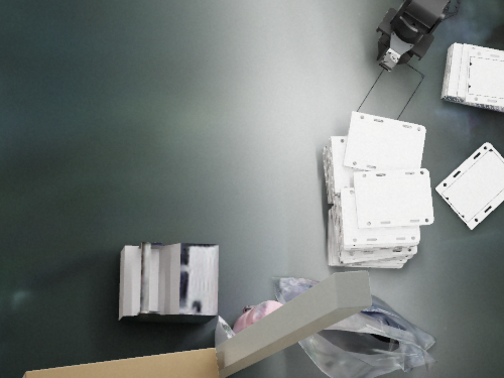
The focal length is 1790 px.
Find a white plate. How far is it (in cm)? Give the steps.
Position in the image: (489, 170)
Endpoints: (460, 165), (497, 205)
Size in the image = sqrt((497 - 460)**2 + (205 - 165)**2) = 54 px
Real size ~ 10.4 cm
Depth = focal length * real size / size in the image = 1790 * 10.4 / 54 = 344.7 cm
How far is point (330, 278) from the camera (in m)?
2.02
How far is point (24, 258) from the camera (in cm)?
324.2
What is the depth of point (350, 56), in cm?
343.1
